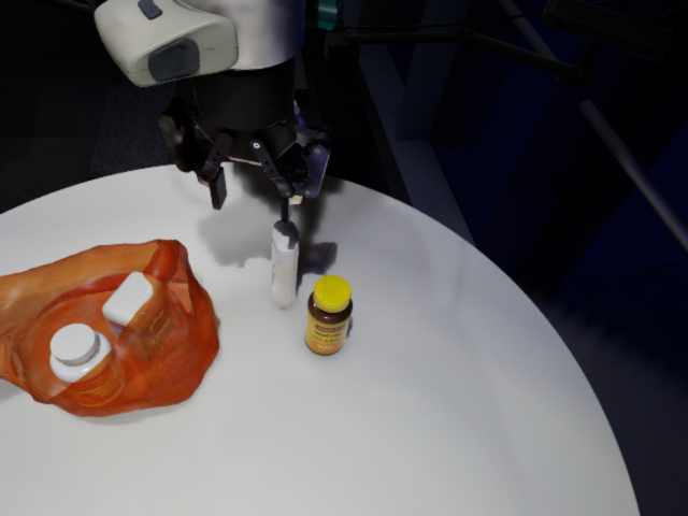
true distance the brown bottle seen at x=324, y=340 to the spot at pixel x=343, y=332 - 2.4 cm
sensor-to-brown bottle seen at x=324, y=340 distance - 57.9 cm
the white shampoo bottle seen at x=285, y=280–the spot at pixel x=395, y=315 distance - 15.6 cm
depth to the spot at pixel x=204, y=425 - 54.7 cm
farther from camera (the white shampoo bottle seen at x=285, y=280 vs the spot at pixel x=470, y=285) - the spot at pixel x=470, y=285
